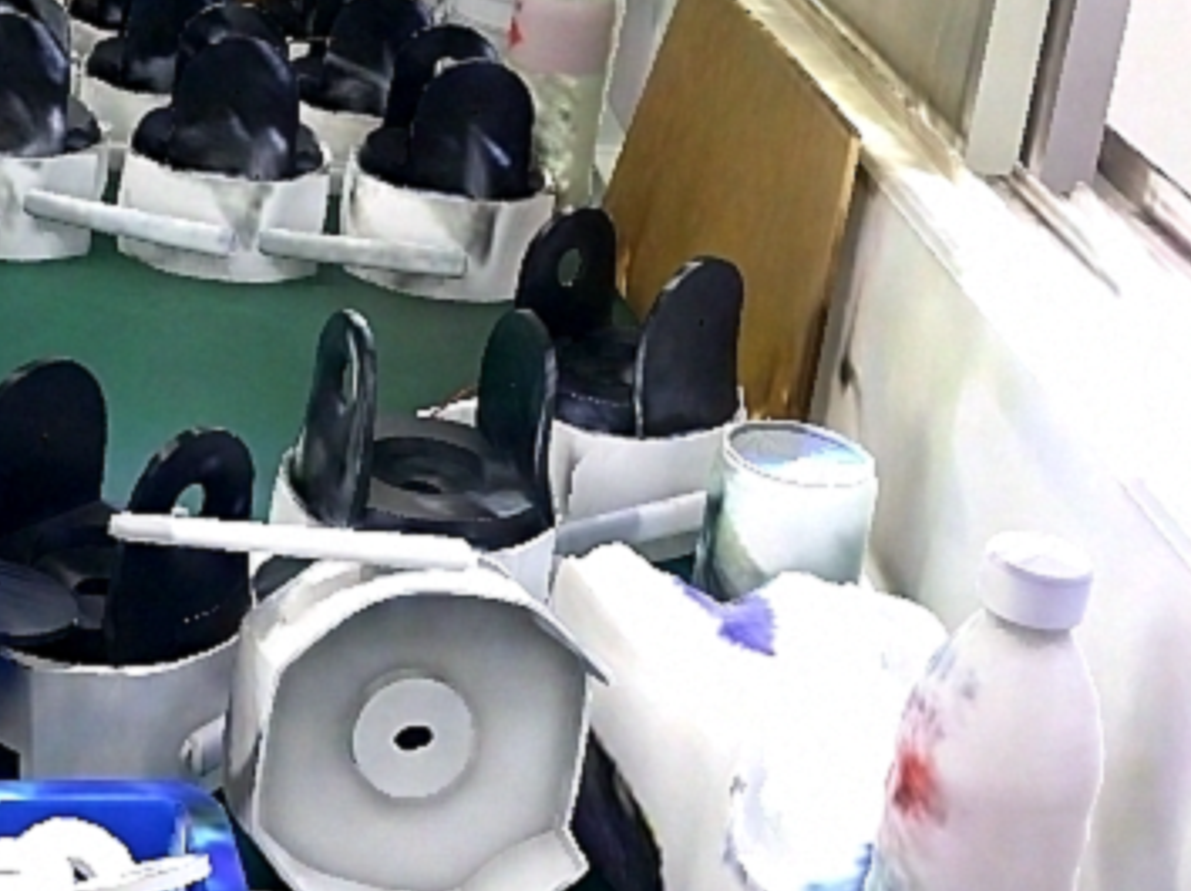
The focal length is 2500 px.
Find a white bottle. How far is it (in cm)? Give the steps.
Location: (970, 801)
Opposite edges: (895, 740), (1099, 787)
Size in the image = sqrt((1099 - 895)^2 + (787 - 740)^2) = 209 px
True size: about 5.8 cm
Depth = focal length * true size / size in the image = 2500 * 5.8 / 209 = 69.4 cm
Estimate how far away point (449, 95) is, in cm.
140.6
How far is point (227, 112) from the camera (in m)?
1.397
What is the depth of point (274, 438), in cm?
121.3
